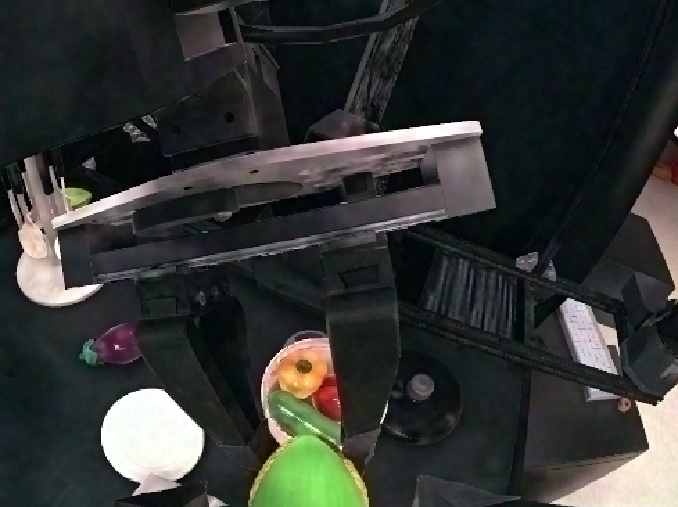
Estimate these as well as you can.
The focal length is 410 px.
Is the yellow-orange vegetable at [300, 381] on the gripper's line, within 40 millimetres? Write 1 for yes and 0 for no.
0
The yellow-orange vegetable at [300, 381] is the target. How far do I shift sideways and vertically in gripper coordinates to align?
Left: 0.7 centimetres, then down: 8.4 centimetres.
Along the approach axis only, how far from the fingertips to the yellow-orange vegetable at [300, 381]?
26.9 centimetres.
